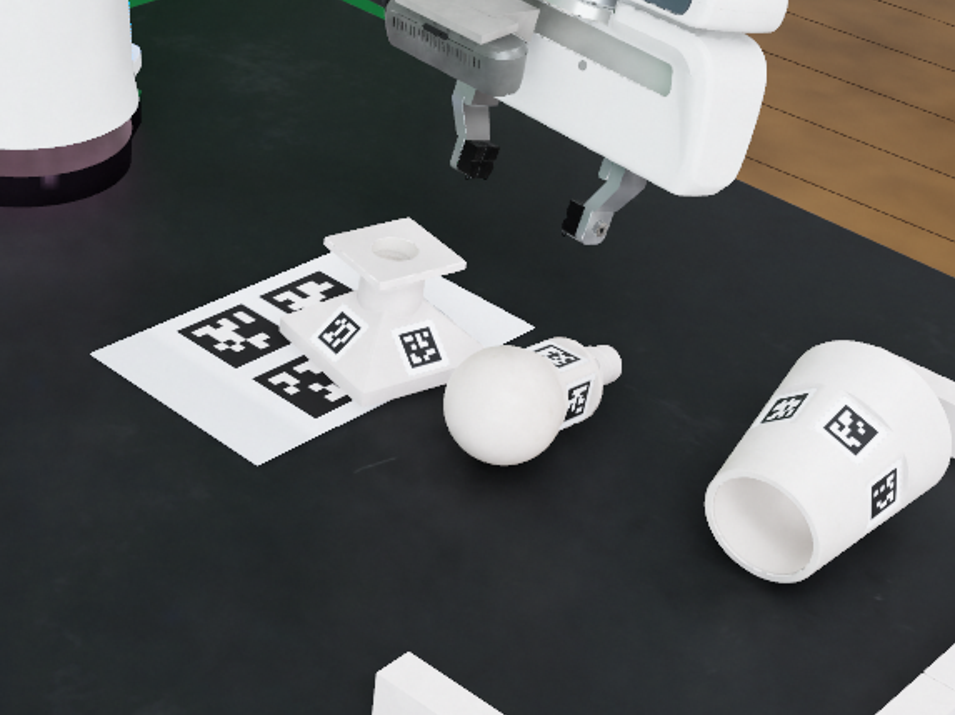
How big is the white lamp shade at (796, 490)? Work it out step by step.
Real size ≈ 12.2 cm
Endpoints: (731, 556), (916, 371)
Apparent size = √((916 - 731)² + (556 - 371)²) = 262 px
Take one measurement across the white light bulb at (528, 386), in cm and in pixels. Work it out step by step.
Real size ≈ 5.1 cm
Endpoints: (497, 345), (561, 429)
Apparent size = √((561 - 497)² + (429 - 345)²) = 106 px
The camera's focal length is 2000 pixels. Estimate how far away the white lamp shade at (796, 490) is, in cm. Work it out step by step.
Depth = focal length · real size / apparent size = 2000 · 12.2 / 262 = 93.1 cm
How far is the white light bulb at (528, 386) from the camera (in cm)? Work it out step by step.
Depth = focal length · real size / apparent size = 2000 · 5.1 / 106 = 96.2 cm
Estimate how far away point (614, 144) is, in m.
0.94
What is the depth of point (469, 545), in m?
0.93
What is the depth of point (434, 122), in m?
1.33
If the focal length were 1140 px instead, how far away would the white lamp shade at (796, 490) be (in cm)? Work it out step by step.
Depth = focal length · real size / apparent size = 1140 · 12.2 / 262 = 53.1 cm
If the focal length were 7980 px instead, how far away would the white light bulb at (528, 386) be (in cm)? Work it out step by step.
Depth = focal length · real size / apparent size = 7980 · 5.1 / 106 = 383.9 cm
